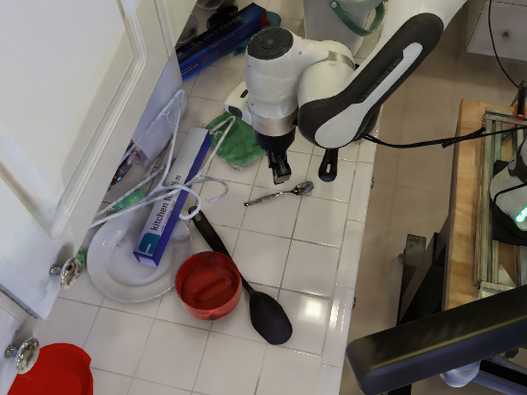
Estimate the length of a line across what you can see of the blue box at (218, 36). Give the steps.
Real size ≈ 7.7 cm
Edge pixels: (212, 27), (228, 52)
Apparent size = √((228 - 212)² + (52 - 27)²) = 30 px
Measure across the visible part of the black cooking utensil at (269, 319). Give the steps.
Real size ≈ 12.8 cm
Edge pixels: (249, 284), (283, 343)
Apparent size = √((283 - 249)² + (343 - 284)²) = 68 px
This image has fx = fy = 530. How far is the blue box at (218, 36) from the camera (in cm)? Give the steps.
Depth = focal length · real size / apparent size = 530 · 7.7 / 30 = 136.0 cm
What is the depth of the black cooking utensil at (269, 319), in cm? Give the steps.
Depth = focal length · real size / apparent size = 530 · 12.8 / 68 = 99.8 cm
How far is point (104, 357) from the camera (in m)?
0.975
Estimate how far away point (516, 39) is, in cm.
243.0
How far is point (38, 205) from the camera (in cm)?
47.4
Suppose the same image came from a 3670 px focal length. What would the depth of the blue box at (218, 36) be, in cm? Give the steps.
Depth = focal length · real size / apparent size = 3670 · 7.7 / 30 = 942.0 cm
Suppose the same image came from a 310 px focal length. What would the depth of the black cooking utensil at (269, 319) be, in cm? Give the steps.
Depth = focal length · real size / apparent size = 310 · 12.8 / 68 = 58.4 cm
